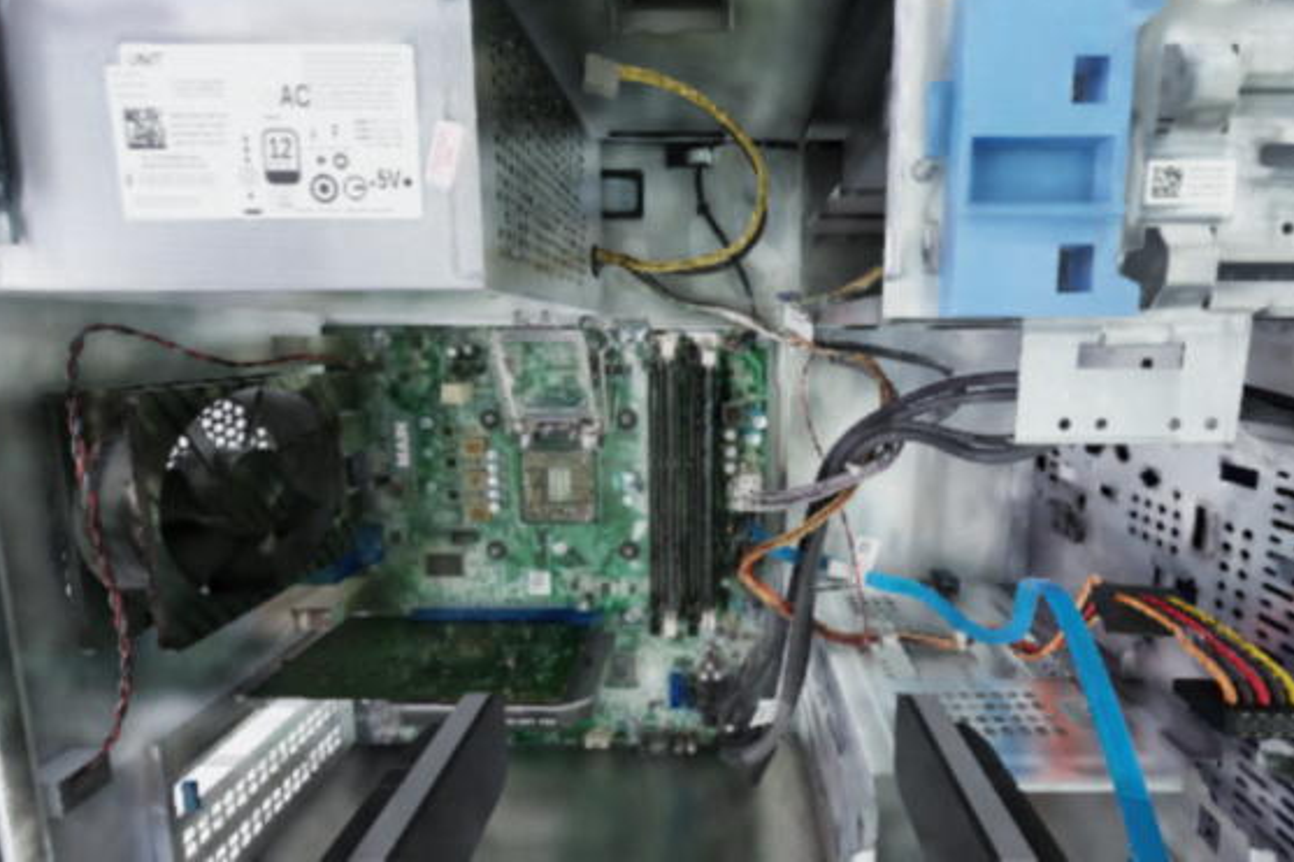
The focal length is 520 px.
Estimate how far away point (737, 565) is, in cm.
28.9
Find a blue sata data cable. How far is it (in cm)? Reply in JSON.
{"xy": [1141, 844], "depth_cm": 11.9}
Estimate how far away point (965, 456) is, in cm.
20.0
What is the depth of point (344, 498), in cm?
25.7
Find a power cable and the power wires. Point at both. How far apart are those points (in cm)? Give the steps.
Power cable: pixel (1241, 702), depth ≈ 12.4 cm
Power wires: pixel (837, 484), depth ≈ 23.6 cm
Gap in the image plane ≈ 7.7 cm
Depth gap = 23.6 − 12.4 = 11.2 cm
Distance = √(gap in the image plane² + depth gap²) = √(7.7² + 11.2²) = 13.6 cm
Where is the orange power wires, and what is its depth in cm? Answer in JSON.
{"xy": [832, 507], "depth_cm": 24.1}
